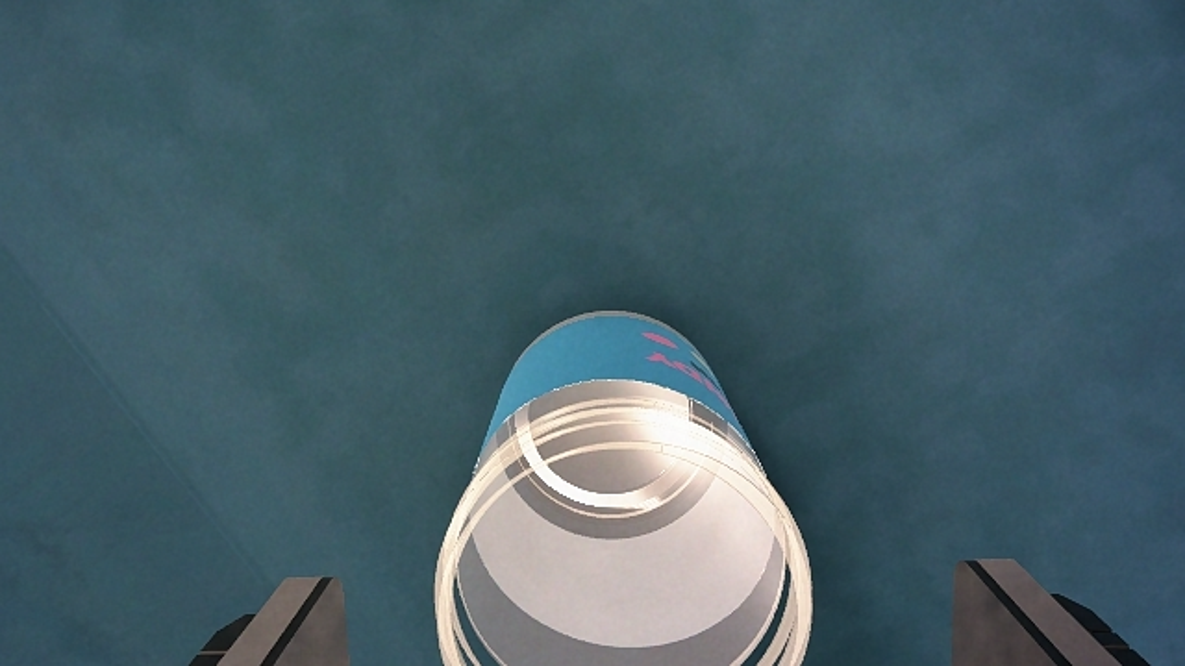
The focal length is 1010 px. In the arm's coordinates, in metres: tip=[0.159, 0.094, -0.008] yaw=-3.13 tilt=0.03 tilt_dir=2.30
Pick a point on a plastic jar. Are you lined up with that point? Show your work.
Plastic jar: pixel (695, 537)
Spot straight below the gripper: (640, 572)
Offset right in the image: about 0.009 m
Offset up in the image: about 0.006 m
Image right, in the arm's axes = (cos(yaw), sin(yaw)) = (cos(-3.13), sin(-3.13)) = (-1.000, -0.012)
Image up, in the arm's axes = (-sin(yaw), cos(yaw)) = (0.012, -1.000)
Move = offset right * image right + offset up * image up = 0.009 * (-1.000, -0.012) + 0.006 * (0.012, -1.000) = (-0.009, -0.006) m
Goal = tip + move = (0.159, 0.094) + (-0.009, -0.006) = (0.150, 0.088) m
Distance to move = sqrt((-0.009)^2 + (-0.006)^2) = 0.011 m
Lined up (within 0.02 m)? 0.011 < 0.02, so yes
